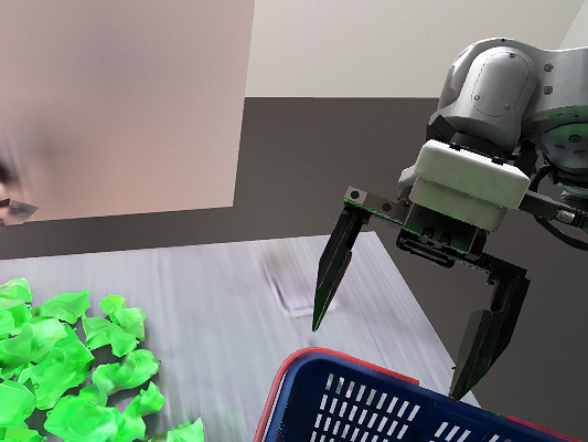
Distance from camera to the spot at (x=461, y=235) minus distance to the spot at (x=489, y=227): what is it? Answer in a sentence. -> Taking the spot at (x=489, y=227) as the reference, the spot at (x=461, y=235) is farther away by 4.5 centimeters.
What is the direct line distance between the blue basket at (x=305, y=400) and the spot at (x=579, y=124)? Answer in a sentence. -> distance from the blue basket at (x=305, y=400) to the spot at (x=579, y=124) is roughly 25.4 centimeters
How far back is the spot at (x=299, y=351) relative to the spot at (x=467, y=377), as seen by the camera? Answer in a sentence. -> The spot at (x=299, y=351) sits deeper in the scene than the spot at (x=467, y=377), by 6.1 centimeters.
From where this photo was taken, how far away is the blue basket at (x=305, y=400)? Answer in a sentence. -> The blue basket at (x=305, y=400) sits 33.5 centimeters from the camera.
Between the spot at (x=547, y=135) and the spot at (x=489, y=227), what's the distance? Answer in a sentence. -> Going straight from the spot at (x=547, y=135) to the spot at (x=489, y=227) covers 12.2 centimeters.
